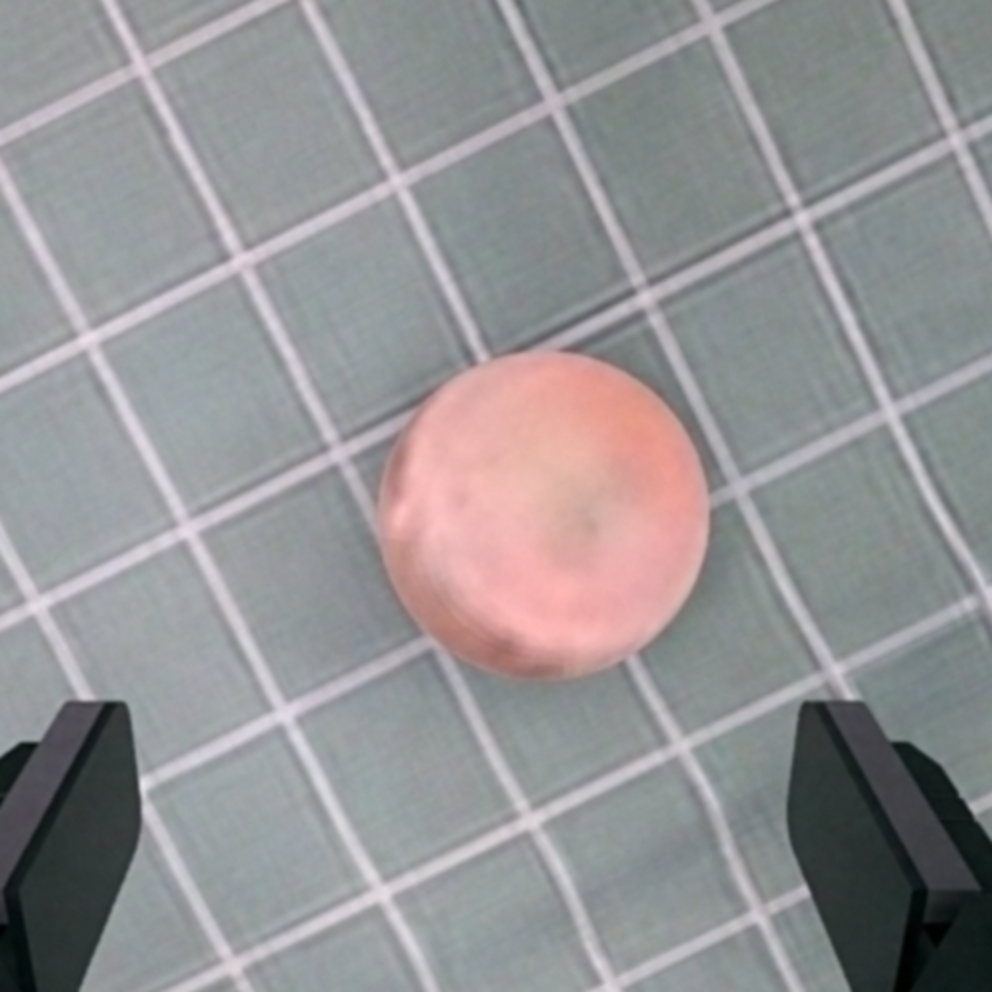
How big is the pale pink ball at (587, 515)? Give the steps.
Physical size: about 6.1 cm
Opposite edges: (378, 515), (708, 515)
Apparent size = 708 - 378 = 330 px
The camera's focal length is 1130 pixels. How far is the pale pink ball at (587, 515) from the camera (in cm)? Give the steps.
Distance from the camera = focal length * physical size / apparent size = 1130 * 6.1 / 330 = 20.9 cm
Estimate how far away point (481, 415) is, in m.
0.20
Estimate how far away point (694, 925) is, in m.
0.26
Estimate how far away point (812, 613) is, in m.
0.26
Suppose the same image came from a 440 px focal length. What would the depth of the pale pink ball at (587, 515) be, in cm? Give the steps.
Distance from the camera = focal length * physical size / apparent size = 440 * 6.1 / 330 = 8.1 cm
